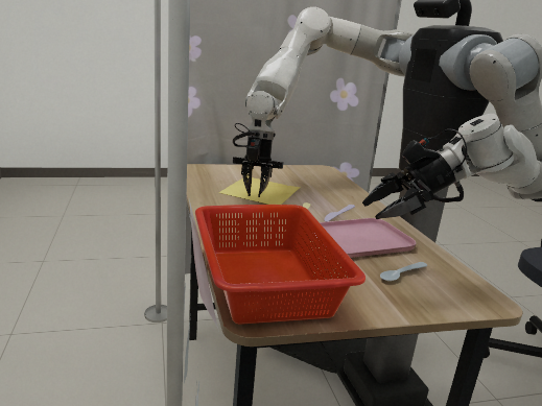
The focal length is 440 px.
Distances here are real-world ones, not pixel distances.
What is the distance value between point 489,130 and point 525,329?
1.65 meters

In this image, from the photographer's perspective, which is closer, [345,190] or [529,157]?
[529,157]

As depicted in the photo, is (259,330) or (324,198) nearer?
(259,330)

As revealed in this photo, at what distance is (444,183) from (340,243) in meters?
0.31

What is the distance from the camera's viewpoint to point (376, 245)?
1105 millimetres

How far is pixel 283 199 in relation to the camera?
135.2cm

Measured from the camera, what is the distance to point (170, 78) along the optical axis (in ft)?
1.50

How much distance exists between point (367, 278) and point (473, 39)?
24.69 inches

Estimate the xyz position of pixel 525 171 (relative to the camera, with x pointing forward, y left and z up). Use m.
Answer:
(0.932, -0.523, 0.065)

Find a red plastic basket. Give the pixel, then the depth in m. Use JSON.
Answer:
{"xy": [284, 277], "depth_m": 0.927}

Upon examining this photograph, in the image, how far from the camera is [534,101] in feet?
3.35

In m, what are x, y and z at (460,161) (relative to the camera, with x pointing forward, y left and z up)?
(0.870, -0.365, 0.081)

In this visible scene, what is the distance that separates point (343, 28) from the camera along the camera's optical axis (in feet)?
4.33

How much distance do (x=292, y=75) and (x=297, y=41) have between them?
0.12 m

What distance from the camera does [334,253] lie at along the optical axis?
2.781 feet

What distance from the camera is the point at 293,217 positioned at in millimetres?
1033

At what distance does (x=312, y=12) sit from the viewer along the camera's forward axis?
1.31 metres

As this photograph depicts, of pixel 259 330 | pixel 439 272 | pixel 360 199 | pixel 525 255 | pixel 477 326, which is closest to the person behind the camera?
pixel 259 330
